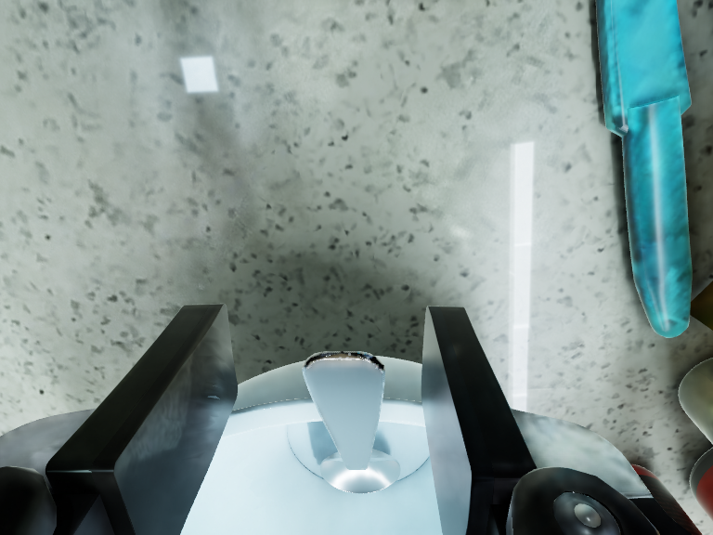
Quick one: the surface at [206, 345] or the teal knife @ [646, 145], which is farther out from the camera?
teal knife @ [646, 145]
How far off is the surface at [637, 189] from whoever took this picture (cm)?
14.3
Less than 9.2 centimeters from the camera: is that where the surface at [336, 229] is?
Nope.
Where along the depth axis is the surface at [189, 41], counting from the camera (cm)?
14.0
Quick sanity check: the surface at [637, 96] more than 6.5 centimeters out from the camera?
Yep.
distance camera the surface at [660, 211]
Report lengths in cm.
14.3
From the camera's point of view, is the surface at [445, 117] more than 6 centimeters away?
Yep.
